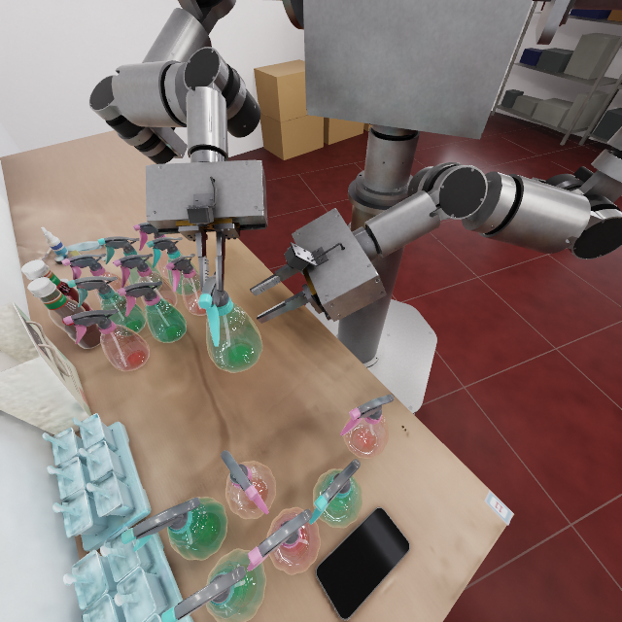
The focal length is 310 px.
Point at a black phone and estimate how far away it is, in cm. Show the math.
Pixel: (341, 578)
Opposite edges: (328, 597), (398, 527)
Size in the image = √((398 − 328)² + (597 − 527)²) = 99 px
Physical size ≈ 15.3 cm
Depth = focal length × physical size / size in the image = 310 × 15.3 / 99 = 47.9 cm
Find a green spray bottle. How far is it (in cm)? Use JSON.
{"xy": [190, 542], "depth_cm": 44.9}
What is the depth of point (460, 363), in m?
1.598
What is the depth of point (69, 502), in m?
0.503
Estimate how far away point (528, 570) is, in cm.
106.9
